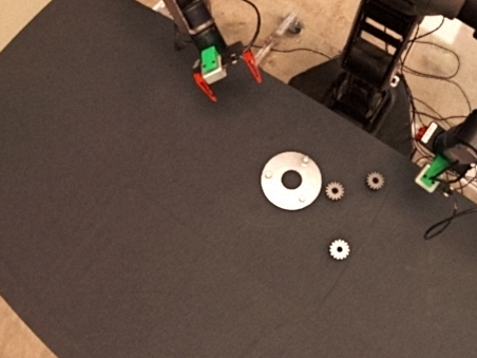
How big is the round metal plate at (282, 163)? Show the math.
True size ~ 13.6 cm
Edge pixels: (261, 180), (320, 180)
Size in pixels = 320 - 261 = 59 px
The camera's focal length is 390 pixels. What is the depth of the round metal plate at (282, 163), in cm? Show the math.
Depth = focal length * true size / size in pixels = 390 * 13.6 / 59 = 89.9 cm
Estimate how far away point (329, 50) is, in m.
2.14
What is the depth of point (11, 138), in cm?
93.3
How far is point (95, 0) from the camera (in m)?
1.12
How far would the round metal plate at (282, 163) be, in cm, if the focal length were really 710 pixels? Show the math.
Depth = focal length * true size / size in pixels = 710 * 13.6 / 59 = 163.7 cm
